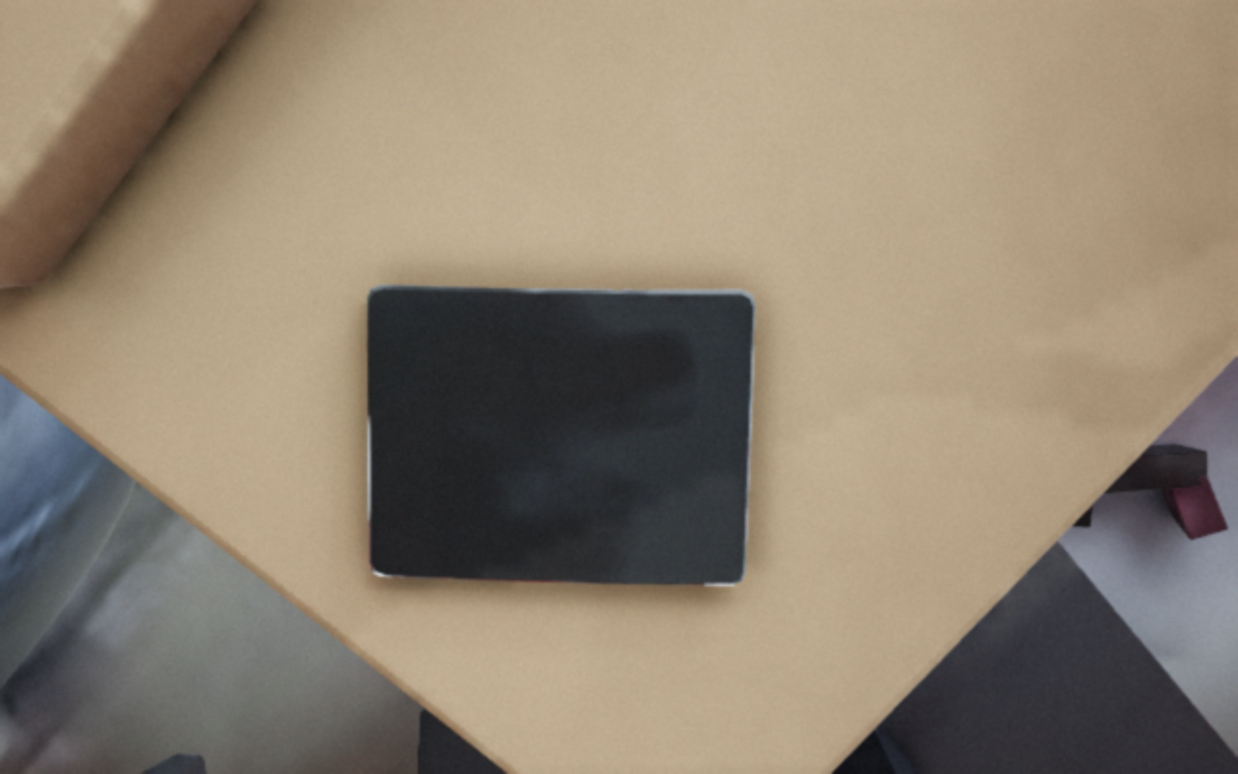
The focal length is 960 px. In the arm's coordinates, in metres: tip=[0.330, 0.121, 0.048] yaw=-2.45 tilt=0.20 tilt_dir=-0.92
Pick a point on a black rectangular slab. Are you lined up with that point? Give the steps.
Black rectangular slab: at (503, 488)
Where the gripper would land: (629, 570)
Error right in the image ≈ -0.024 m
Error up in the image ≈ 0.016 m
Image right, in the arm's axes = (cos(yaw), sin(yaw)) = (cos(-2.45), sin(-2.45)) = (-0.770, -0.638)
Image up, in the arm's axes = (-sin(yaw), cos(yaw)) = (0.638, -0.770)
Move = error right * image right + error up * image up = -0.024 * (-0.770, -0.638) + 0.016 * (0.638, -0.770) = (0.029, 0.003) m
Goal = tip + move = (0.330, 0.121) + (0.029, 0.003) = (0.359, 0.124) m
Length of the move = sqrt(0.029^2 + 0.003^2) = 0.029 m
Lined up (within 0.02 m)? 0.029 >= 0.02, so no
